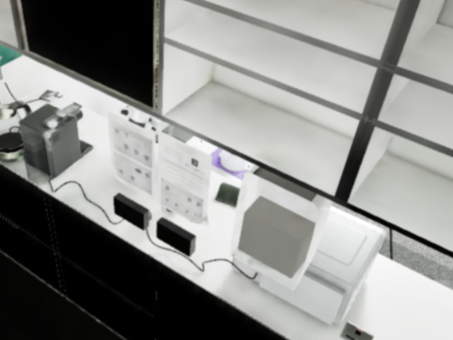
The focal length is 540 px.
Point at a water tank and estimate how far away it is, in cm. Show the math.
Location: (33, 167)
Endpoints: (31, 132), (40, 185)
Apparent size = sqrt((40 - 31)^2 + (185 - 132)^2) = 54 px
Physical size ≈ 24.0 cm
Distance = focal length * physical size / apparent size = 540 * 24.0 / 54 = 240.0 cm
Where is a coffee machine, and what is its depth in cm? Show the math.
Location: (64, 131)
Endpoints: (41, 106), (79, 159)
Apparent size = sqrt((79 - 41)^2 + (159 - 106)^2) = 65 px
Physical size ≈ 29.2 cm
Distance = focal length * physical size / apparent size = 540 * 29.2 / 65 = 242.6 cm
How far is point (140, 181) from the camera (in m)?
1.86
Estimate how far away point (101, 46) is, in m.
1.62
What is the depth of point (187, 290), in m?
2.07
